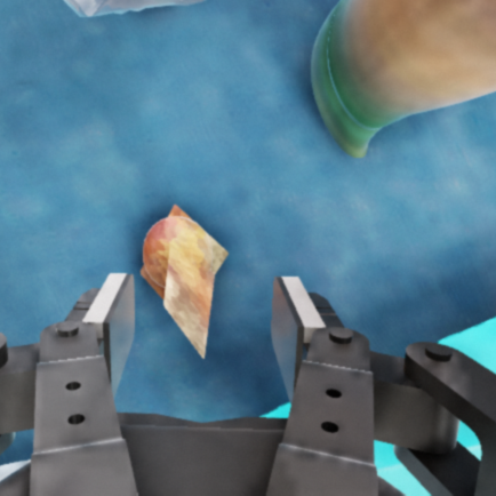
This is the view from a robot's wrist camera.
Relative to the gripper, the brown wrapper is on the left.
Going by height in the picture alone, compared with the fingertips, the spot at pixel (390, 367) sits lower.
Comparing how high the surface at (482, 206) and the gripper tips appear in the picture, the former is higher.
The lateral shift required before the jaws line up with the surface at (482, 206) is 12 centimeters right.
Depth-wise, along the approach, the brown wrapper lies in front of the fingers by 5 centimeters.
